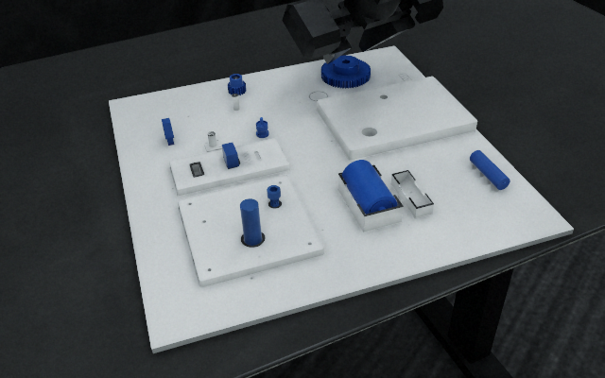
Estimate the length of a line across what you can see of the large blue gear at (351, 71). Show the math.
Physical size ≈ 6.1 cm
Endpoints: (321, 71), (370, 71)
Apparent size = 370 - 321 = 49 px
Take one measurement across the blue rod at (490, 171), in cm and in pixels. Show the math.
Physical size ≈ 5.0 cm
Endpoints: (472, 153), (506, 187)
Apparent size = √((506 - 472)² + (187 - 153)²) = 48 px
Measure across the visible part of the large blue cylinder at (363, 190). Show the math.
Physical size ≈ 3.2 cm
Endpoints: (353, 198), (381, 178)
Apparent size = √((381 - 353)² + (198 - 178)²) = 34 px
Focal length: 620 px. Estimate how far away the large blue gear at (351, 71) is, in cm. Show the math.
Distance from the camera = focal length · physical size / apparent size = 620 · 6.1 / 49 = 77.2 cm
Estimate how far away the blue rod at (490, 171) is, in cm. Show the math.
Distance from the camera = focal length · physical size / apparent size = 620 · 5.0 / 48 = 64.6 cm
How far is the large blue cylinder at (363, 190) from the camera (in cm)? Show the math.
Distance from the camera = focal length · physical size / apparent size = 620 · 3.2 / 34 = 58.4 cm
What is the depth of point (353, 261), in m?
0.539
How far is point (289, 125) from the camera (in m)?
0.703
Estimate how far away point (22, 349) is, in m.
0.487
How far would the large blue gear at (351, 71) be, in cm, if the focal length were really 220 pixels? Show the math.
Distance from the camera = focal length · physical size / apparent size = 220 · 6.1 / 49 = 27.4 cm
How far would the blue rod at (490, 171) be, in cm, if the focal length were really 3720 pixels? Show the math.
Distance from the camera = focal length · physical size / apparent size = 3720 · 5.0 / 48 = 387.5 cm
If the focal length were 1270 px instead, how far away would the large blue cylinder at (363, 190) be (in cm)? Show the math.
Distance from the camera = focal length · physical size / apparent size = 1270 · 3.2 / 34 = 119.5 cm
